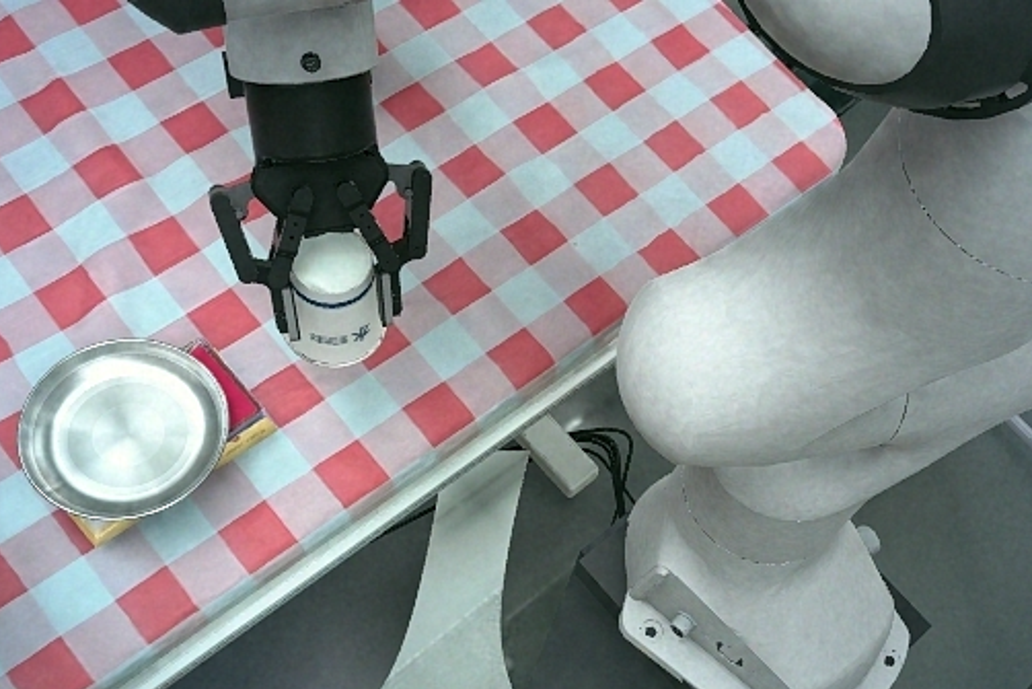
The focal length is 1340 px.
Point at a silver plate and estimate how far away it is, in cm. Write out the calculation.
Position in the image: (85, 434)
Edges: (16, 429), (230, 429)
Size in the image = 230 - 16 = 214 px
True size: about 14.1 cm
Distance from the camera = focal length * true size / size in the image = 1340 * 14.1 / 214 = 88.3 cm
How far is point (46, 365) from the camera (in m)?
0.992
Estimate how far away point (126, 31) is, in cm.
114.0
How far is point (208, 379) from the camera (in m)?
0.959
